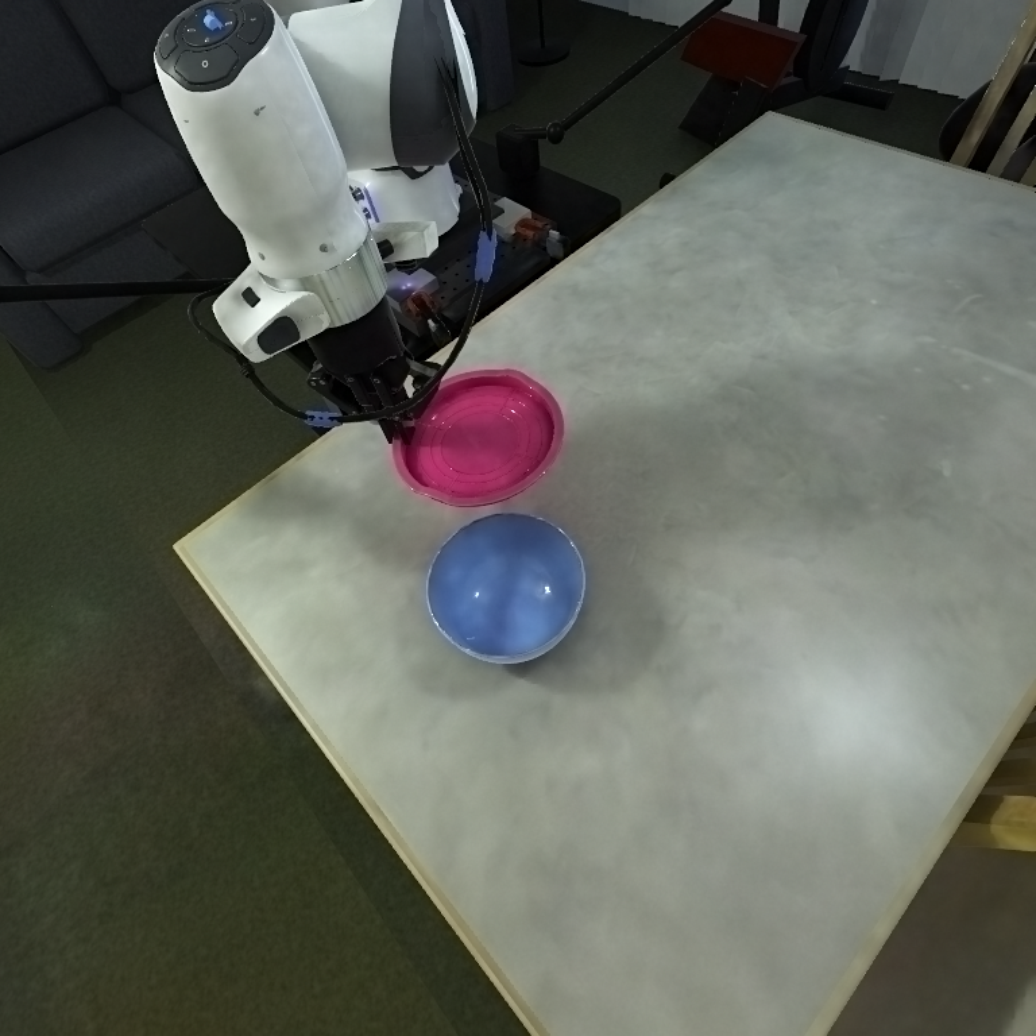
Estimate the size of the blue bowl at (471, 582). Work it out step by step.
Actual span ≈ 14.8 cm
Opposite edges: (471, 655), (540, 518)
Span in the image = √((540 - 471)² + (655 - 518)²) = 153 px
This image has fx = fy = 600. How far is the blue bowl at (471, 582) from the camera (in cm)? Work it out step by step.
Distance from the camera = focal length · actual span / span in the image = 600 · 14.8 / 153 = 58.0 cm
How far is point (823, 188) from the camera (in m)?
0.931
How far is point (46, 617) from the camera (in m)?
1.587
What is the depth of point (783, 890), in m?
0.466
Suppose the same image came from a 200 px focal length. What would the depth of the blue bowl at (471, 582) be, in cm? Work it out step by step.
Distance from the camera = focal length · actual span / span in the image = 200 · 14.8 / 153 = 19.3 cm
